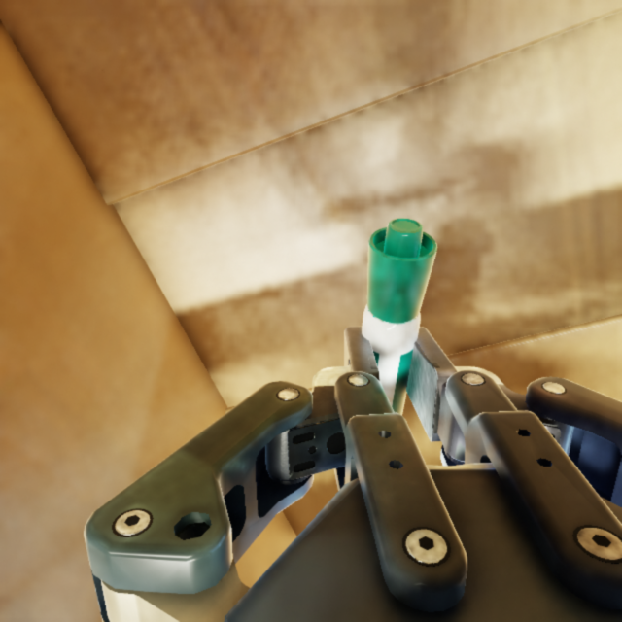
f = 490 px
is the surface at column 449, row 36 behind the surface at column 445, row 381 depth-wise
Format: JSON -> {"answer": true}
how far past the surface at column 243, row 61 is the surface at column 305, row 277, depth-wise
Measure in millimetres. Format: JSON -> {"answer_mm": 44}
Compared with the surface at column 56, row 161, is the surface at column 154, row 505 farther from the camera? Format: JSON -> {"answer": false}
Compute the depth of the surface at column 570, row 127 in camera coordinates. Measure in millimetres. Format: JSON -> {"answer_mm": 171}
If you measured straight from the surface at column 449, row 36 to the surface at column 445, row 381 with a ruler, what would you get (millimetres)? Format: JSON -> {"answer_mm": 109}
